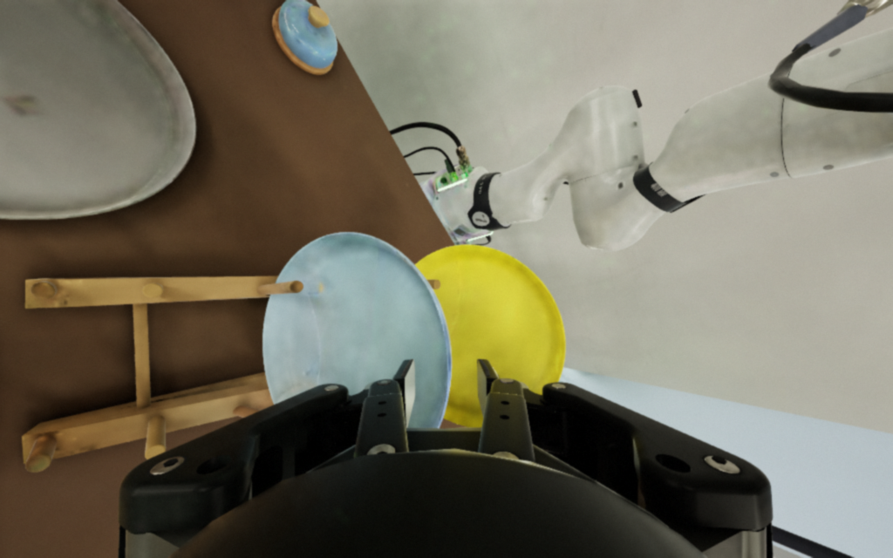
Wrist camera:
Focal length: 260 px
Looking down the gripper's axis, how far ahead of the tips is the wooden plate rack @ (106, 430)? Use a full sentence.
The gripper's remaining advance to be level with the wooden plate rack is 0.029 m.
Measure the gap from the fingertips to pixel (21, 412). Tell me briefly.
Straight-line range from the fingertips to pixel (21, 412): 0.285 m.
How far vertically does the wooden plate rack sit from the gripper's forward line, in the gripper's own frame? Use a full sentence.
In the wrist view, the vertical jog that puts the tool tip in line with the wooden plate rack is 0.046 m down.
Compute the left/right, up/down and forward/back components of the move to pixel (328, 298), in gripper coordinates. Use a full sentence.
You'd move 0.100 m to the left, 0.042 m up and 0.070 m forward.
